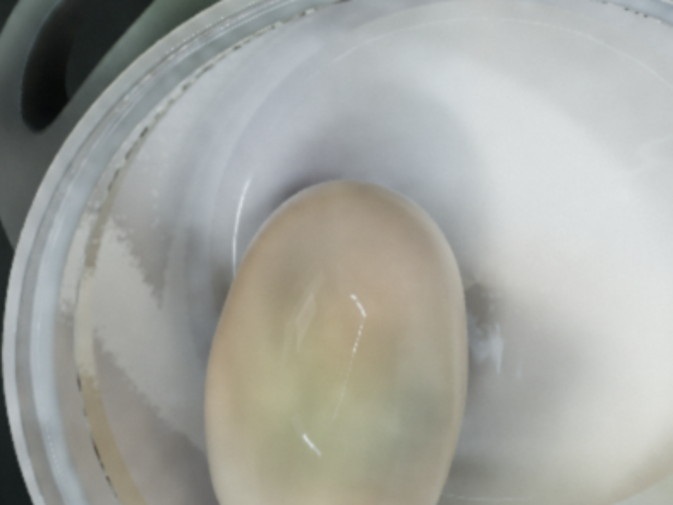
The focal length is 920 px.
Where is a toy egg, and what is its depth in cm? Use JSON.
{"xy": [354, 383], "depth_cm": 12.6}
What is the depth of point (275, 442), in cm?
12.9
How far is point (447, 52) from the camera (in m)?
0.148
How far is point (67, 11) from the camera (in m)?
0.116
